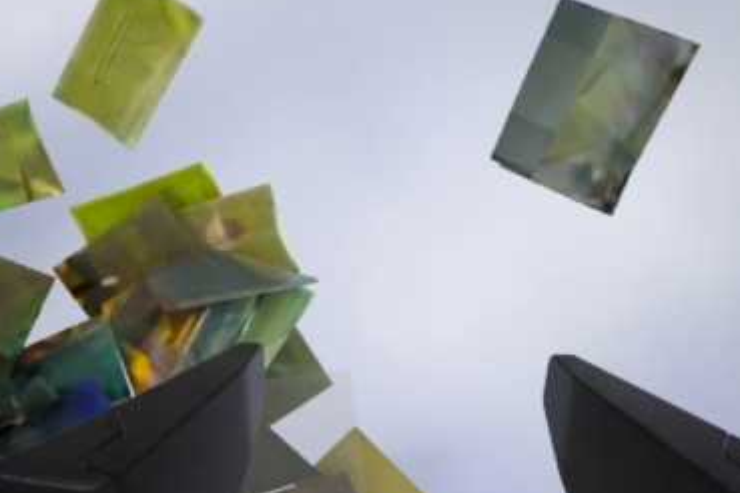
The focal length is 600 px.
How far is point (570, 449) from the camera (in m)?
0.10
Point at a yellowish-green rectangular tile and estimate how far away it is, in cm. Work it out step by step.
Location: (151, 31)
Edges: (82, 31), (170, 80)
Apparent size = √((170 − 82)² + (80 − 31)²) = 101 px
Actual size ≈ 2.7 cm
Depth = focal length × actual size ÷ apparent size = 600 × 2.7 ÷ 101 = 16.0 cm
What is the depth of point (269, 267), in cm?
16.7
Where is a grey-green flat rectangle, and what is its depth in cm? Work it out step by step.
Location: (594, 65)
Edges: (527, 73), (653, 130)
Apparent size = √((653 − 527)² + (130 − 73)²) = 138 px
Actual size ≈ 3.6 cm
Depth = focal length × actual size ÷ apparent size = 600 × 3.6 ÷ 138 = 15.7 cm
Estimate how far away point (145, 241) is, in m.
0.17
